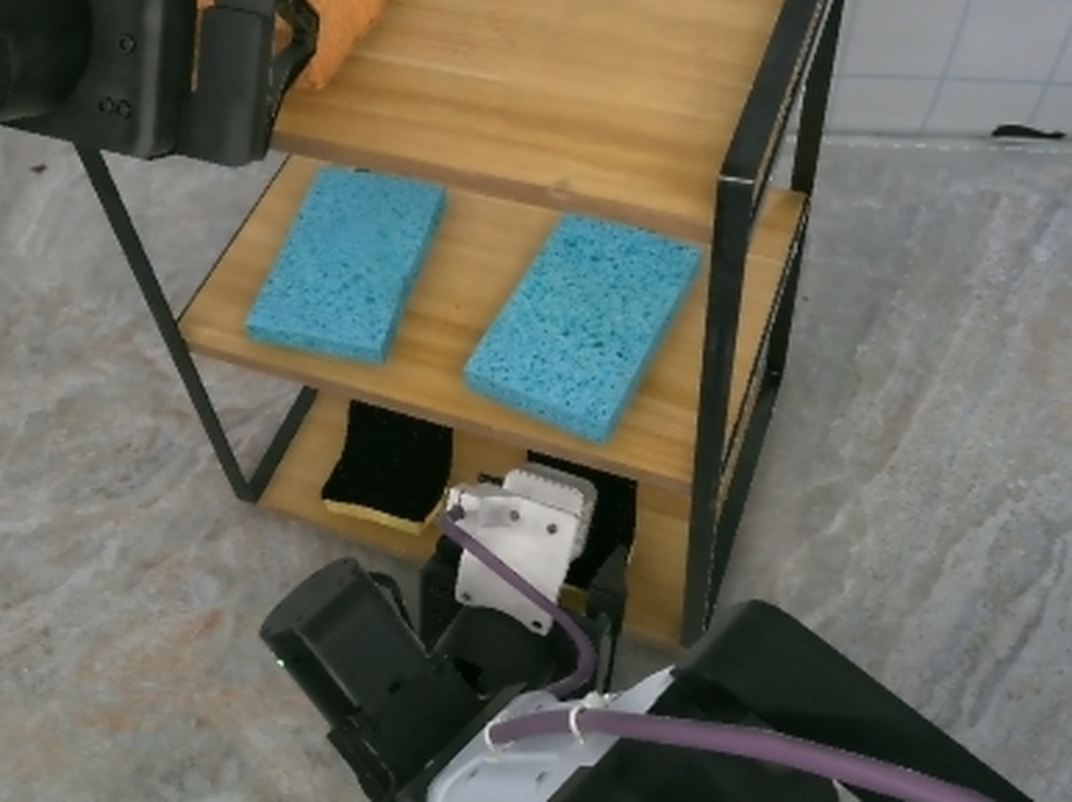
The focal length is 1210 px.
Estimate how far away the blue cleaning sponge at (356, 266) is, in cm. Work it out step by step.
True span ≈ 7.6 cm
Edge pixels: (286, 239), (413, 289)
Span in pixels = sqrt((413 - 286)^2 + (289 - 239)^2) = 136 px
Distance = focal length * true span / span in pixels = 1210 * 7.6 / 136 = 67.6 cm
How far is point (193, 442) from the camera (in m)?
0.816
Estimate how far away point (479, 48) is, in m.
0.494
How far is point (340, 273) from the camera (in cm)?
63.6
